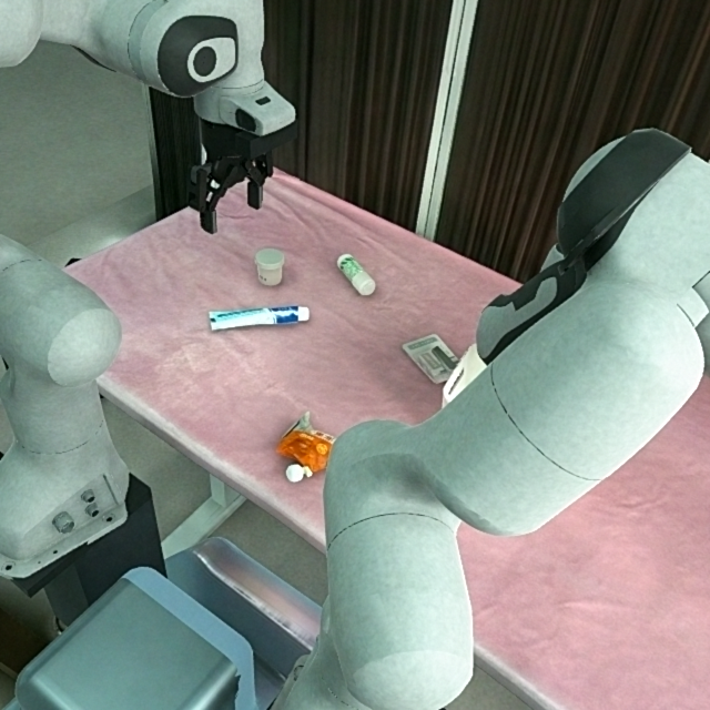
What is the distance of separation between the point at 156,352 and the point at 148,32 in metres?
0.61

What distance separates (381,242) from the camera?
157.1 cm

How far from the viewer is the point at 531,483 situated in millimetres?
472

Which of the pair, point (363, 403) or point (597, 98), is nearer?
point (363, 403)

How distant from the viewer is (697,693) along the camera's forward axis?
2.915 feet

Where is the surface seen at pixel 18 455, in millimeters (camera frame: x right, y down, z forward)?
(-429, 128, 921)

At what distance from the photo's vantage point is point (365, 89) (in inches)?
61.52

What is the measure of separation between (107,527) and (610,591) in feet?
2.26

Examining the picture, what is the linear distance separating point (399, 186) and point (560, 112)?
0.39m

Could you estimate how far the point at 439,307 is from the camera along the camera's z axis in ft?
4.65

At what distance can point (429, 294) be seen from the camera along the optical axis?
144.6cm

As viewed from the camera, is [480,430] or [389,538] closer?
[480,430]

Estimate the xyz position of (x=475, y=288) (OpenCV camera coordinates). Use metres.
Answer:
(0.245, -0.134, 1.471)

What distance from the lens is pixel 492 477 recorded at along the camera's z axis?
480 mm

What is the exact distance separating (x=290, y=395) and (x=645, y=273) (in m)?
0.81

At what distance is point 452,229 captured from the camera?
1.59 metres

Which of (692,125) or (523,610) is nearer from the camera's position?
(523,610)
